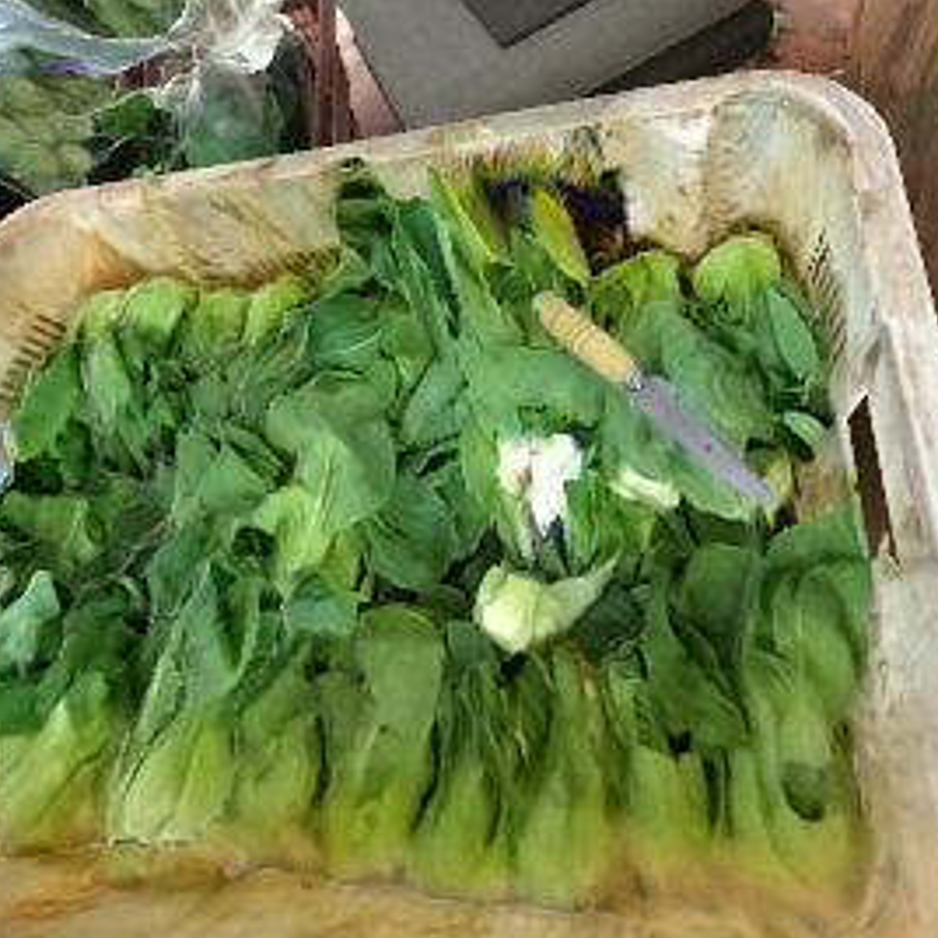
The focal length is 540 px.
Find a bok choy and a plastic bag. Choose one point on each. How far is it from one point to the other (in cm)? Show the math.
Bok choy: pixel (526, 694), depth ≈ 32.0 cm
Plastic bag: pixel (26, 26), depth ≈ 39.0 cm
Gap across the image ≈ 57.2 cm
Depth gap = 39.0 - 32.0 = 7.0 cm
Straight-line distance = √(gap across the image² + depth gap²) = √(57.2² + 7.0²) = 57.6 cm
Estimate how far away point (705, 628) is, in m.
0.343
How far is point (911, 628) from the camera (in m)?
0.222
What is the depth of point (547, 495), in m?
0.365
